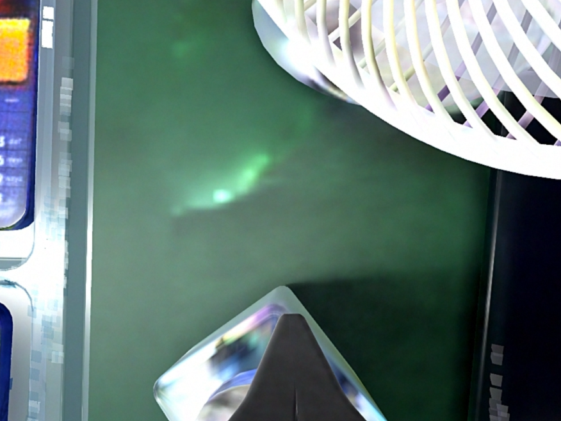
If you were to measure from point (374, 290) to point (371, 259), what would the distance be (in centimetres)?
1.4

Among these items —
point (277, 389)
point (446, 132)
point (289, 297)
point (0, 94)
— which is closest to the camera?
point (277, 389)

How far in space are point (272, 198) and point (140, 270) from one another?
0.07m

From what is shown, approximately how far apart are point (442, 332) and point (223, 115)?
13.9 cm

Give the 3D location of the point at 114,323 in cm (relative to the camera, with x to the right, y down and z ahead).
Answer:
(-7.5, 5.1, 24.6)

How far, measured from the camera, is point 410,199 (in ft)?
0.81

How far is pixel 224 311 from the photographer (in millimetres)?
246

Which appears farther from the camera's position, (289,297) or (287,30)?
(289,297)

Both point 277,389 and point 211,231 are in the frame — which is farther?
point 211,231

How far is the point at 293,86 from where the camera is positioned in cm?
24.8

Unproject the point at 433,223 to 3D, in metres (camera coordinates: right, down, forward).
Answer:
(0.069, 0.006, 0.246)

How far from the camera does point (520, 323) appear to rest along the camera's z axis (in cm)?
23.4

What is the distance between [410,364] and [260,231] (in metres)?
0.09

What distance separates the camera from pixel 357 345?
0.24m

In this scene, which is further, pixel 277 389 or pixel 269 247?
pixel 269 247

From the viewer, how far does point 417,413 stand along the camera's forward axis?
244 millimetres

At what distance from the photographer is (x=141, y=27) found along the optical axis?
0.817ft

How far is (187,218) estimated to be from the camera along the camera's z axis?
0.25m

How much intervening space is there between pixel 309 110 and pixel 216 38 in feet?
0.18

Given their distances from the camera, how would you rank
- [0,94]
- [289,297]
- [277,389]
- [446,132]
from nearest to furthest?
[277,389], [446,132], [289,297], [0,94]

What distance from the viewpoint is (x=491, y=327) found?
23.4 cm

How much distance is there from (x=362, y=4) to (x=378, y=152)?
0.13 m

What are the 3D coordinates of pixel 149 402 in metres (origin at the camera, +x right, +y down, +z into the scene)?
(-0.058, 0.086, 0.245)
